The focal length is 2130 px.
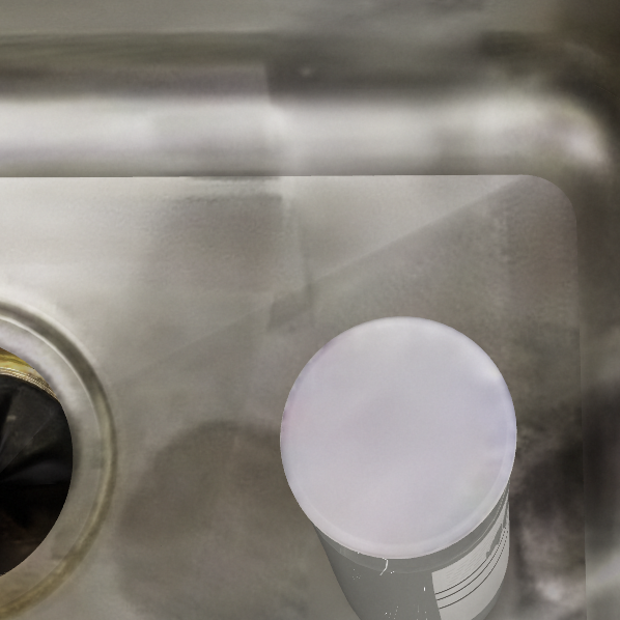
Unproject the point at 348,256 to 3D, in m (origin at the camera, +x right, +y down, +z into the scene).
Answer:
(0.013, -0.018, 0.716)

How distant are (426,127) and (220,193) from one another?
0.073 metres

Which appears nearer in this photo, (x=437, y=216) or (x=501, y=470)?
(x=501, y=470)

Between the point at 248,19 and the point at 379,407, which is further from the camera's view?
the point at 248,19

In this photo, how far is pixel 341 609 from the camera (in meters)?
0.682

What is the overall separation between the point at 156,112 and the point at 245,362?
0.091m

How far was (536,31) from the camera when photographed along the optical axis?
698 mm

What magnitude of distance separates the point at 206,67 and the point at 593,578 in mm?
212

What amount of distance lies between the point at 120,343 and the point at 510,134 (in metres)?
0.149

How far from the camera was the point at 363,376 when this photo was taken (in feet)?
1.593

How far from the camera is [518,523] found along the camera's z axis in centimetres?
68.4

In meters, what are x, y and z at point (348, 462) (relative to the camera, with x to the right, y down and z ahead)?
(0.009, 0.035, 0.481)

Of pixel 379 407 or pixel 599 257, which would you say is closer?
pixel 379 407

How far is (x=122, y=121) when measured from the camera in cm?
72.5

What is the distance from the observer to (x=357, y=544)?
1.566ft

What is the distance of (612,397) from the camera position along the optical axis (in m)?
0.692

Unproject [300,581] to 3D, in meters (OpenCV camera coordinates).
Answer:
(-0.003, 0.087, 0.686)

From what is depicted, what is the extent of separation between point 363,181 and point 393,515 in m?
0.259

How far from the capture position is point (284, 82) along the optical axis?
28.24 inches

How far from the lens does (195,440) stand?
704 millimetres
